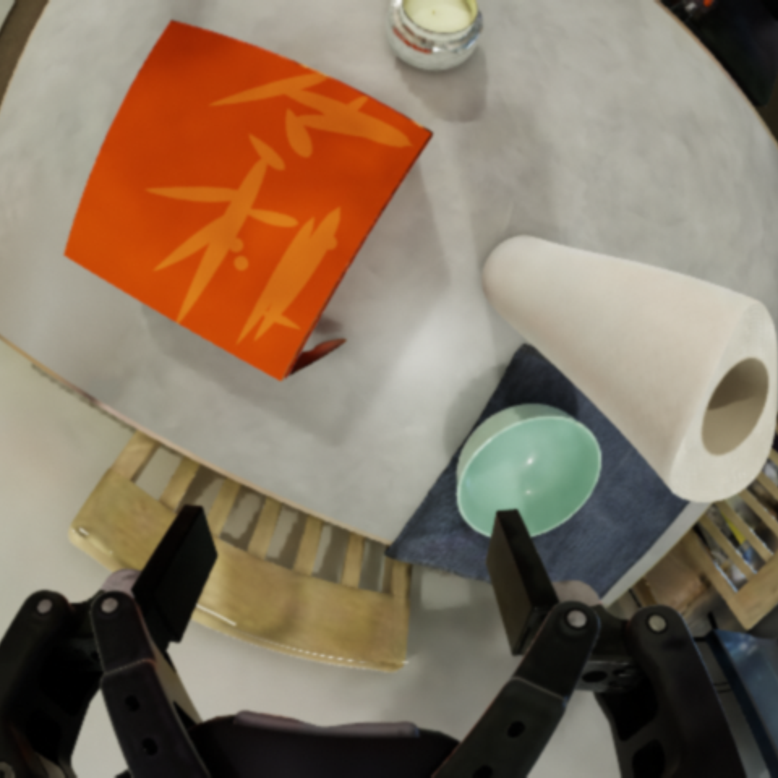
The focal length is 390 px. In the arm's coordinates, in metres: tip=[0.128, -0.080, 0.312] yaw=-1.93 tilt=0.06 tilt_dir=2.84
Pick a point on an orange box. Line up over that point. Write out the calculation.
Orange box: pixel (242, 162)
Where the gripper would land: (367, 315)
Error right in the picture ≈ -0.077 m
Error up in the picture ≈ 0.130 m
Picture right, in the arm's axes = (cos(yaw), sin(yaw)) = (cos(-1.93), sin(-1.93)) = (-0.352, -0.936)
Picture up, in the arm's axes = (-sin(yaw), cos(yaw)) = (0.936, -0.352)
Move = error right · picture right + error up · picture up = -0.077 · (-0.352, -0.936) + 0.130 · (0.936, -0.352) = (0.149, 0.026) m
Target = tip + move = (0.128, -0.080) + (0.149, 0.026) = (0.277, -0.054) m
Distance to move = √(0.149² + 0.026²) = 0.151 m
Lined up to begin with (within 0.02 m)? 0.151 ≥ 0.02, so no
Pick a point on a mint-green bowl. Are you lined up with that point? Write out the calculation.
Mint-green bowl: pixel (525, 443)
Where the gripper would land: (367, 315)
Error right in the picture ≈ 0.173 m
Error up in the picture ≈ -0.138 m
Picture right, in the arm's axes = (cos(yaw), sin(yaw)) = (cos(-1.93), sin(-1.93)) = (-0.352, -0.936)
Picture up, in the arm's axes = (-sin(yaw), cos(yaw)) = (0.936, -0.352)
Move = error right · picture right + error up · picture up = 0.173 · (-0.352, -0.936) + (-0.138) · (0.936, -0.352) = (-0.190, -0.113) m
Target = tip + move = (0.128, -0.080) + (-0.190, -0.113) = (-0.062, -0.193) m
Distance to move = √((-0.190)² + (-0.113)²) = 0.221 m
Lined up (within 0.02 m)? 0.221 ≥ 0.02, so no
